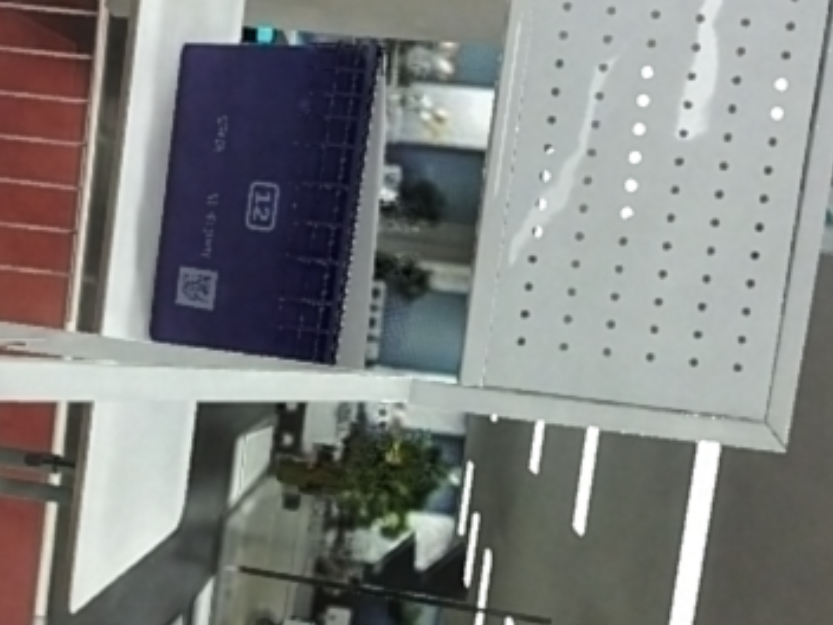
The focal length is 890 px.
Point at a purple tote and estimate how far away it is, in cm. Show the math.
Position in the image: (230, 252)
Edges: (165, 182), (378, 205)
Apparent size = √((378 − 165)² + (205 − 182)²) = 214 px
True size ≈ 36.3 cm
Depth = focal length × true size ÷ apparent size = 890 × 36.3 ÷ 214 = 151.0 cm
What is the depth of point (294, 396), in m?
0.440
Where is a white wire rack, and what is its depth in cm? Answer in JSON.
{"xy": [789, 242], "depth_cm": 50.2}
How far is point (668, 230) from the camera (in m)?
0.506
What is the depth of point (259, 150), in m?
1.391
